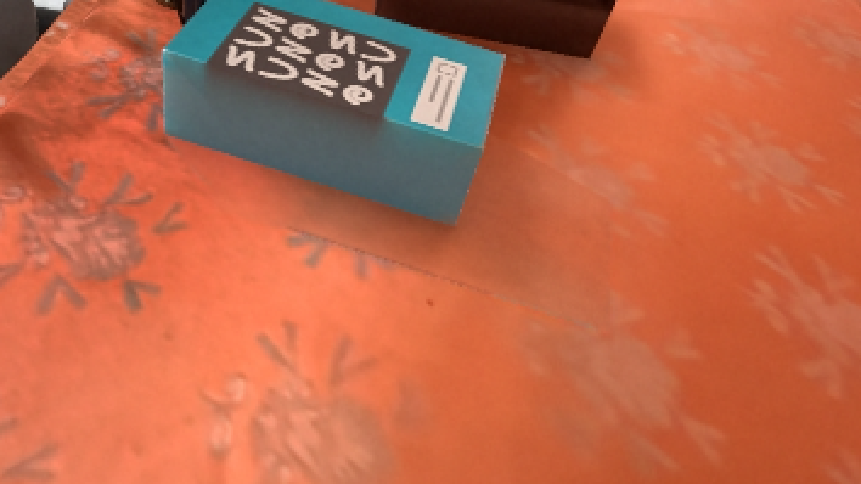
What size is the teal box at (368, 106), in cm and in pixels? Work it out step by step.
Real size ≈ 18.4 cm
Endpoints: (167, 46), (486, 142)
Size in pixels = √((486 − 167)² + (142 − 46)²) = 333 px
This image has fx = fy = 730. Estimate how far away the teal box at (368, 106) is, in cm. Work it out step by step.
Distance from the camera = focal length × real size / size in pixels = 730 × 18.4 / 333 = 40.3 cm
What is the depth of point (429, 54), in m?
0.448
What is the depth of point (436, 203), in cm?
42.5
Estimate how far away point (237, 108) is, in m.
0.417
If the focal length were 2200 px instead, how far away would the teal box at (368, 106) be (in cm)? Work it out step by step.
Distance from the camera = focal length × real size / size in pixels = 2200 × 18.4 / 333 = 121.6 cm
